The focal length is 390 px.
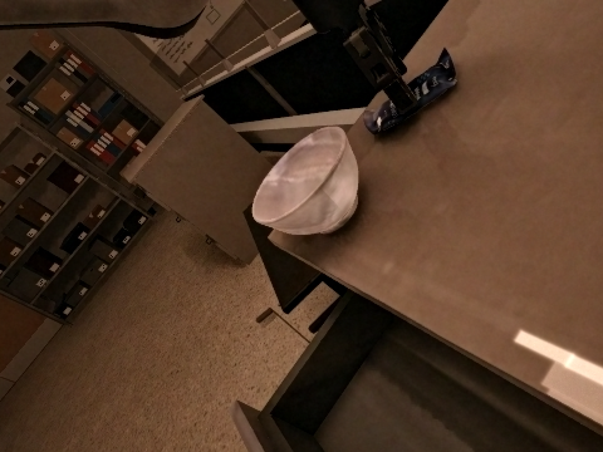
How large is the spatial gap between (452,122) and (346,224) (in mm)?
149

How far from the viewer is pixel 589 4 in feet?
1.173

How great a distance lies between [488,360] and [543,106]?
0.720 ft

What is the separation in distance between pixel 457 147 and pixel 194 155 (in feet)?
6.601

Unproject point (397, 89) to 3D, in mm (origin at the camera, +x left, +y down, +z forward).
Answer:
(-100, -143, 409)

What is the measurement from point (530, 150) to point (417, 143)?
128 millimetres

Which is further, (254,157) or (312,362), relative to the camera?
(254,157)

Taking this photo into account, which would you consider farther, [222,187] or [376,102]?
[222,187]

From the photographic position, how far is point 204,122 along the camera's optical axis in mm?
2194

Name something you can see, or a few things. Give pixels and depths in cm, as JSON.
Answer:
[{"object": "white bowl", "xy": [308, 176], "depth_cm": 46.9}, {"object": "snack bar", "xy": [390, 114], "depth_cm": 46.1}]

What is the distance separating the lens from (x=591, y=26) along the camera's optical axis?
338 mm

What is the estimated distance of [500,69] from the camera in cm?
39.2

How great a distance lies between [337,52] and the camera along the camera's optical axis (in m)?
1.307

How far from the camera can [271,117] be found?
2289 millimetres

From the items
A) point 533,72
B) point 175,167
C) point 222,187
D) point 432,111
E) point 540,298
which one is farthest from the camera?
point 222,187

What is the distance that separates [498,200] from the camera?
0.966 feet

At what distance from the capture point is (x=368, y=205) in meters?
0.408

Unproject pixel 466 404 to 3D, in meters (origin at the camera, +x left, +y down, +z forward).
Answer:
(-0.188, 0.204, 0.446)
